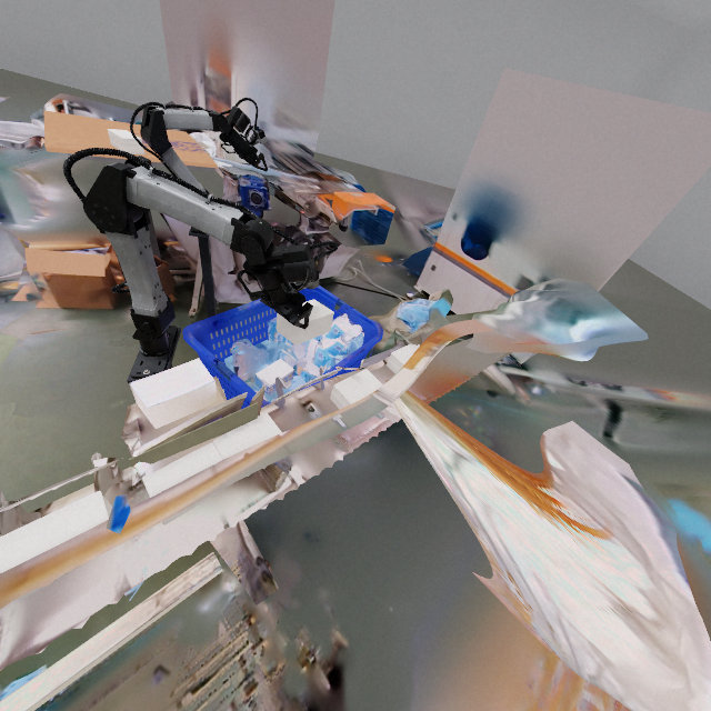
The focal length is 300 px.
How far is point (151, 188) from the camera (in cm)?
50.9
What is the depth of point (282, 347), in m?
1.451
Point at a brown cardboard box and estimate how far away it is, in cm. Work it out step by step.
Location: (86, 279)
Endpoints: (70, 306), (72, 253)
Size in the image = sqrt((72 - 70)^2 + (306 - 253)^2) = 53 px
Real size: about 35.8 cm
Distance from the camera = focal length * real size / size in the image = 300 * 35.8 / 53 = 202.6 cm
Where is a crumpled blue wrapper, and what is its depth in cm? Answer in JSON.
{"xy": [244, 350], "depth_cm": 127.9}
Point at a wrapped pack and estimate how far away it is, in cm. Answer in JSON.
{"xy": [321, 352], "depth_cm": 136.3}
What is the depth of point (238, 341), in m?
1.295
